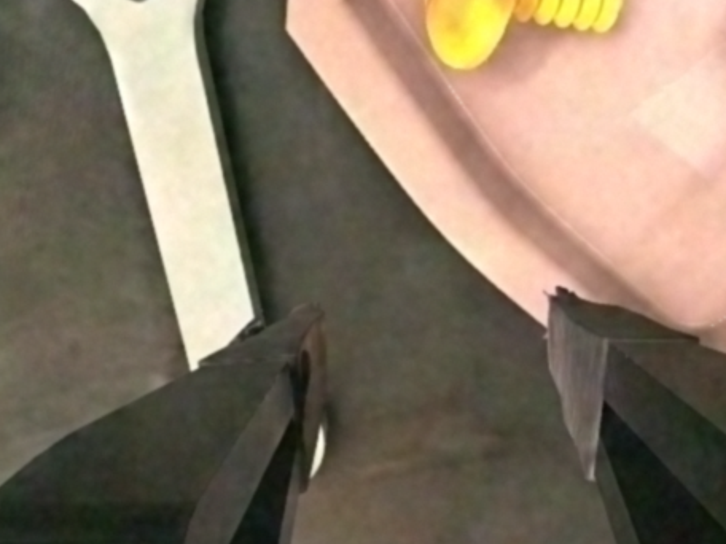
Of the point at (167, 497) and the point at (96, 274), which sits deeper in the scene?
point at (96, 274)

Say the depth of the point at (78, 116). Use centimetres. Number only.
20.2

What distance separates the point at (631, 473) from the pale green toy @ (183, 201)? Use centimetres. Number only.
12.0

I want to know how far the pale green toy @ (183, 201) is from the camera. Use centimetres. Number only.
19.9

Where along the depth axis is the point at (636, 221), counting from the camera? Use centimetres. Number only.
20.5

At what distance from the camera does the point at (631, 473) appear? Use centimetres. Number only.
11.9

